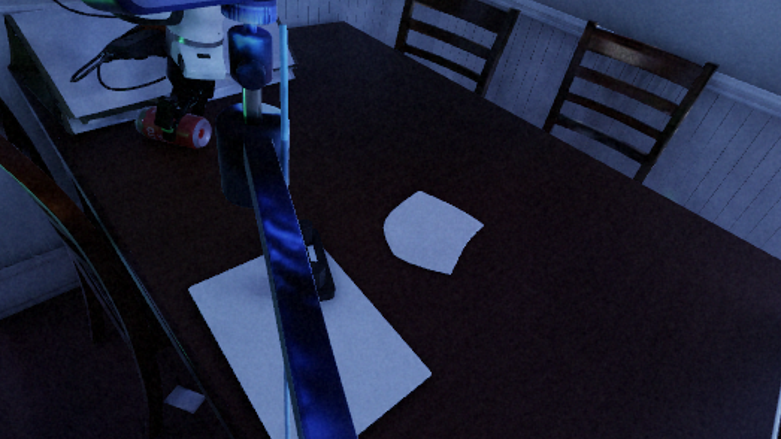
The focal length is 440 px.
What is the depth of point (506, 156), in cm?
105.9
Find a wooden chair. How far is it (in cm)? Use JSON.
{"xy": [100, 275], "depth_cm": 73.7}
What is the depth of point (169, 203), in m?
0.743
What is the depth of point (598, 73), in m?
1.511
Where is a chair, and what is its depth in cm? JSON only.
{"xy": [665, 61], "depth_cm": 140.7}
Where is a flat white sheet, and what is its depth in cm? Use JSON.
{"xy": [426, 233], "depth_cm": 78.9}
